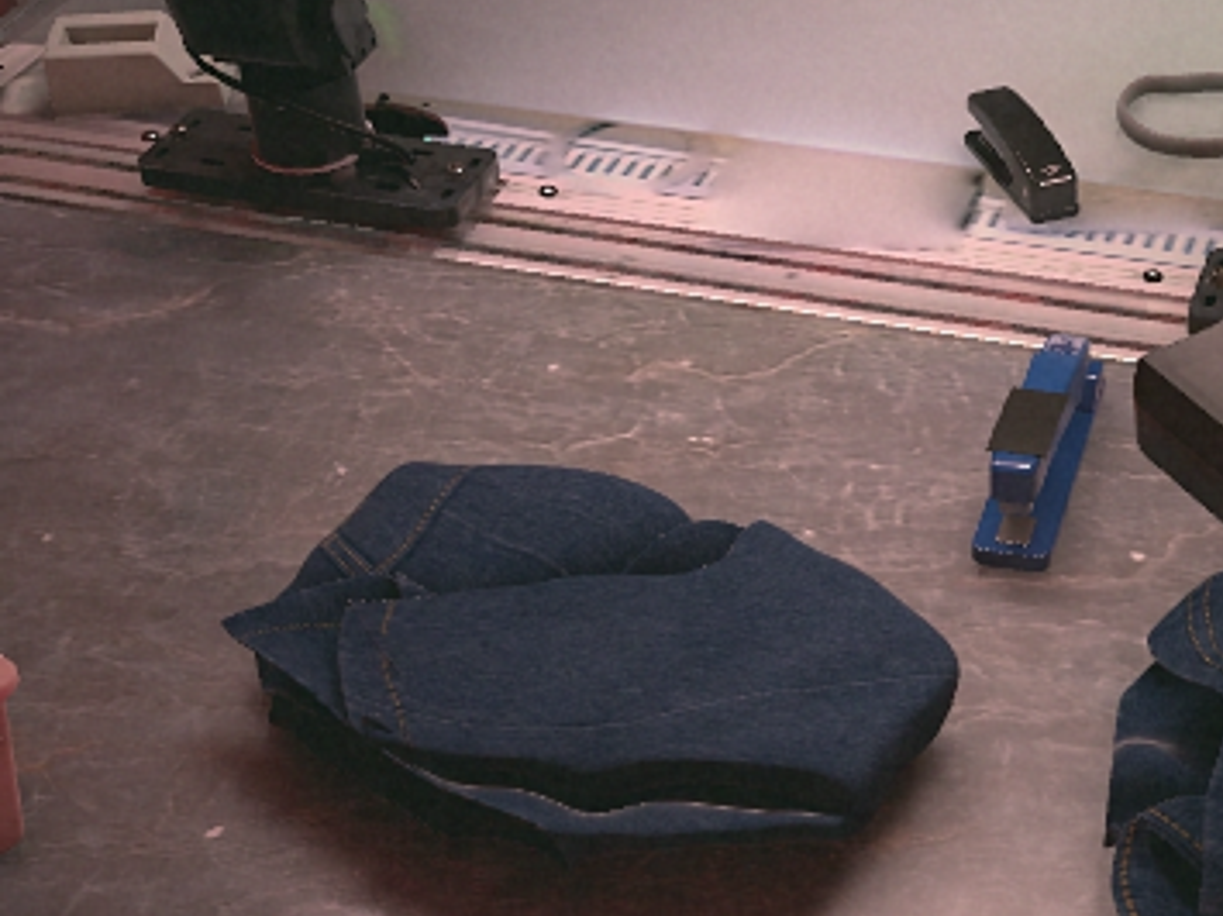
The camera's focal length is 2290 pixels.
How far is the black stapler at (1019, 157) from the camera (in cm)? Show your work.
Real size: about 4.3 cm
Edges: (994, 178), (1050, 132)
Size in the image = sqrt((1050 - 994)^2 + (178 - 132)^2) = 72 px
Distance = focal length * real size / size in the image = 2290 * 4.3 / 72 = 136.8 cm
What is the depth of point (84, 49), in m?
1.371
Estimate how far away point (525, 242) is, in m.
1.276
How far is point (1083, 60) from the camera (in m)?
1.422
